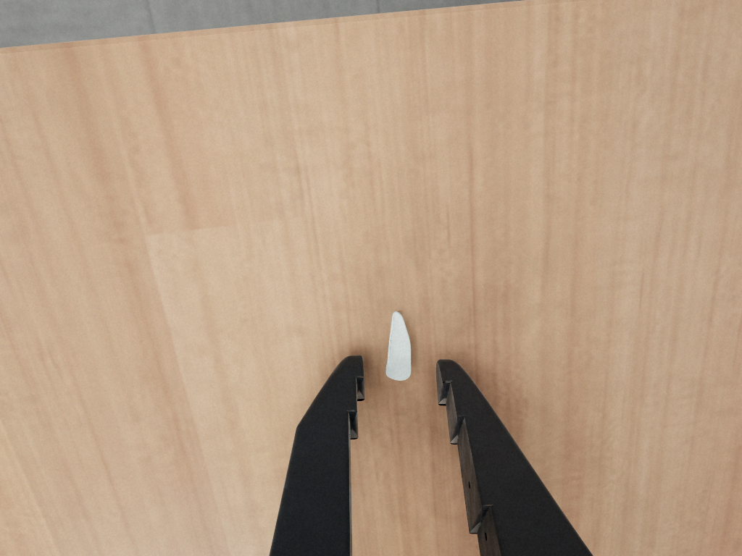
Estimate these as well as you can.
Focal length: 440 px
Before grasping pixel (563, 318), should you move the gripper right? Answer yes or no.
Yes.
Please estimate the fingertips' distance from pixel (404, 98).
The gap between the jaw tips and pixel (404, 98) is about 2.6 inches.
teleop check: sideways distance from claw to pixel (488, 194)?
The left/right displacement of pixel (488, 194) relative to the tool tip is 1.1 inches right.
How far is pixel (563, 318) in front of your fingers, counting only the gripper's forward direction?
The remaining forward travel before the fingers are even with pixel (563, 318) is 0.4 inches.
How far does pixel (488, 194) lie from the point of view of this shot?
From the lens, pixel (488, 194) is about 4.4 inches away.
